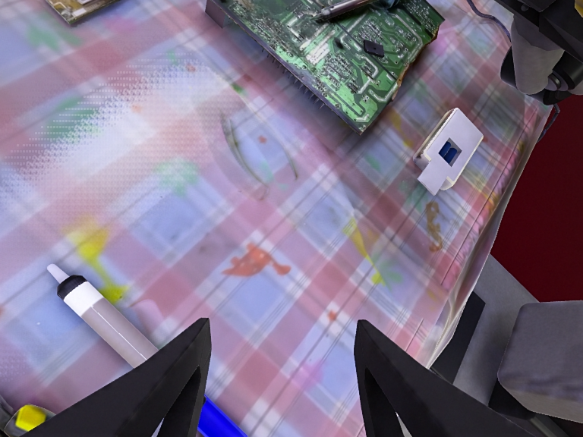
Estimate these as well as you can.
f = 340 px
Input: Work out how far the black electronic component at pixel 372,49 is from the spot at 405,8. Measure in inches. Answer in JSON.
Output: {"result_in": 4.1}
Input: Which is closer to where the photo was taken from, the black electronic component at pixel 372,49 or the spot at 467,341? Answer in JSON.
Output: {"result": "black electronic component at pixel 372,49"}
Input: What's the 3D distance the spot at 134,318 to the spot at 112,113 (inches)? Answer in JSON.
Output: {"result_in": 7.1}
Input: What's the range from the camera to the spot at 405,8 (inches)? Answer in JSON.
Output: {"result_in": 16.8}
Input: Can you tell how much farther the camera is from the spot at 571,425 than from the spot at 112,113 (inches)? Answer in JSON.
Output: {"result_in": 10.5}
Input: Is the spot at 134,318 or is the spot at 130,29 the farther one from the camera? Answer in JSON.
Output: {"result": "spot at 130,29"}
